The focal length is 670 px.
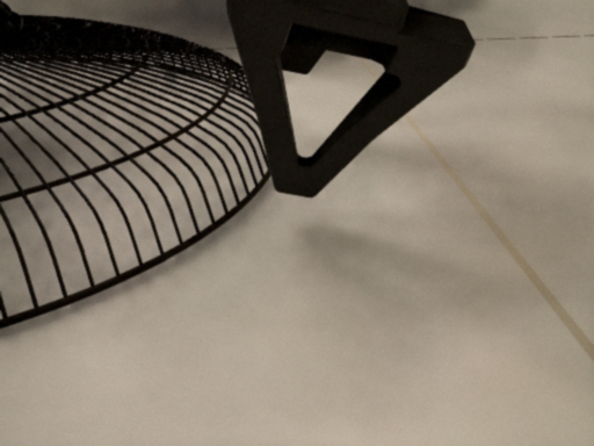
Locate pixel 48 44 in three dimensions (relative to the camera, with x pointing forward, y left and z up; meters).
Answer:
(0.276, 0.102, 0.073)

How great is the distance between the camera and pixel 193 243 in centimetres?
22.0

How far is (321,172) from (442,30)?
6.3 cm

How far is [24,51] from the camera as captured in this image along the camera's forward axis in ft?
0.867

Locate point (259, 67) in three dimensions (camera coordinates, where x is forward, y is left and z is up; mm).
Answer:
(188, 11, 43)

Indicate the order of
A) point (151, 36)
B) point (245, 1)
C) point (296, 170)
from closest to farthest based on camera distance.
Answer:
point (245, 1), point (296, 170), point (151, 36)

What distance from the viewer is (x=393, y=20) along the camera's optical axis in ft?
0.569

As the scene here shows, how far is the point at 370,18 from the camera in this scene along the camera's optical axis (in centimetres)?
17.3

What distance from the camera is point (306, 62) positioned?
303 mm

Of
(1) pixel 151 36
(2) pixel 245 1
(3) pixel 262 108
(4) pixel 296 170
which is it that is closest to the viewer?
(2) pixel 245 1

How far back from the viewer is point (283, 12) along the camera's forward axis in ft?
0.562

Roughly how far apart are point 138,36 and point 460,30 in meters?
0.182

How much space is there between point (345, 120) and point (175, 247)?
0.223 ft

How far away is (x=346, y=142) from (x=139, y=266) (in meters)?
0.075

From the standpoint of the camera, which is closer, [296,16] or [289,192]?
[296,16]

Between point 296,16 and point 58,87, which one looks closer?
point 296,16

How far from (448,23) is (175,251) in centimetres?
10.7

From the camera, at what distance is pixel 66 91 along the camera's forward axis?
238 mm

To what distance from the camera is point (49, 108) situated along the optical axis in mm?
228

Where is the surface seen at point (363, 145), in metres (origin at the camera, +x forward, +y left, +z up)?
(0.215, -0.021, 0.025)

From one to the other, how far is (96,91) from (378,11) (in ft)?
0.389

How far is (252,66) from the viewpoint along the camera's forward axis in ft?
0.616

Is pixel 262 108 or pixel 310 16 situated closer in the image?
pixel 310 16
